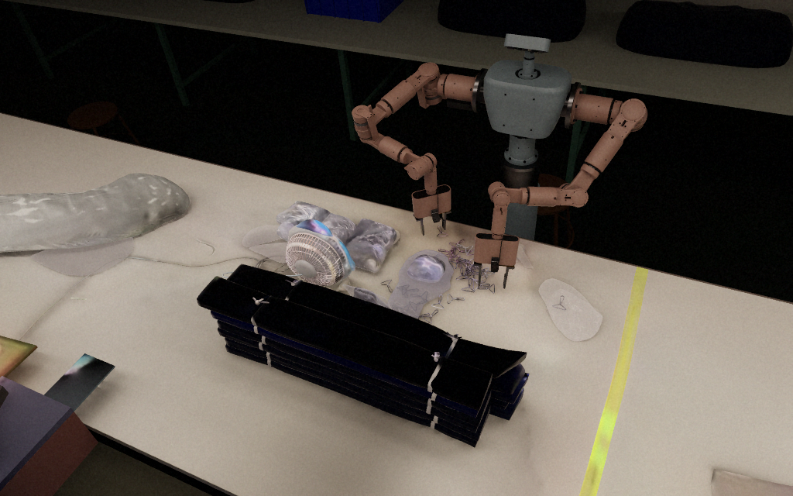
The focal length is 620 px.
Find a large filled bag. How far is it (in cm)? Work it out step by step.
Position in the image: (126, 204)
Edges: (89, 189), (102, 271)
Span in pixels = √((102 − 89)² + (271 − 189)²) = 83 px
Physical span ≈ 36.0 cm
Depth = focal length × physical span ÷ span in pixels = 620 × 36.0 ÷ 83 = 268.9 cm
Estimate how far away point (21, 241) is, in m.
2.531
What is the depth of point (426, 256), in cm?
233.9
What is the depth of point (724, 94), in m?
3.100
